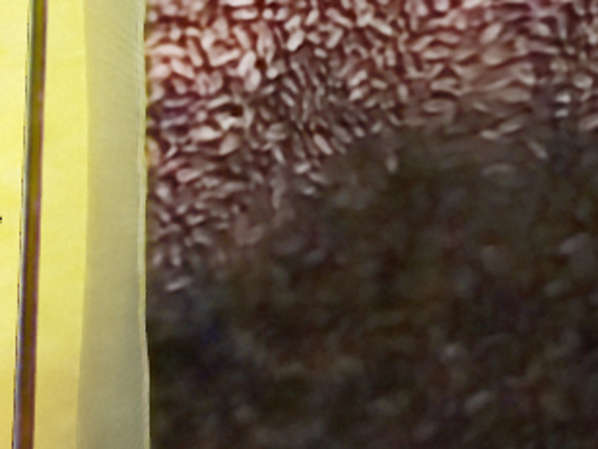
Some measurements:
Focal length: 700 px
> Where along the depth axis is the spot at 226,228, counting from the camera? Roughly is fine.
34cm
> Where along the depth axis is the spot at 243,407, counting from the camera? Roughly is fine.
34cm
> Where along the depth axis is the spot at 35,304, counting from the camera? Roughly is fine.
20cm
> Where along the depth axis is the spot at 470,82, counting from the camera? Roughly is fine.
37cm
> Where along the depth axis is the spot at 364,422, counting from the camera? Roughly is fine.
35cm
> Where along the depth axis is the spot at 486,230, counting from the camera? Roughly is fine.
36cm
